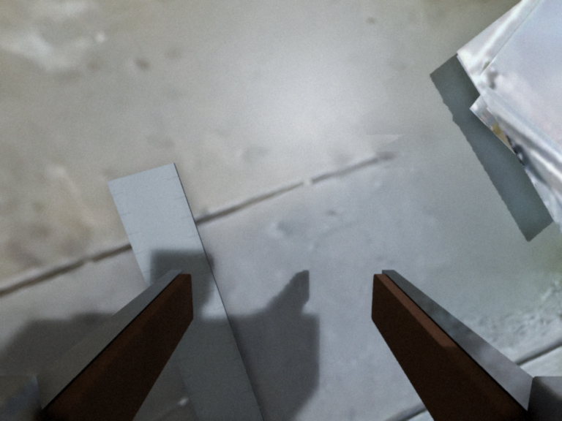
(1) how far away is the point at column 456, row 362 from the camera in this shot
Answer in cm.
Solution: approx. 4.1 cm
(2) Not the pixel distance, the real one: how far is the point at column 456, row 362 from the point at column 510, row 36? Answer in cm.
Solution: approx. 16.1 cm
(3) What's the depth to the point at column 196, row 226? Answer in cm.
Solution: approx. 12.9 cm
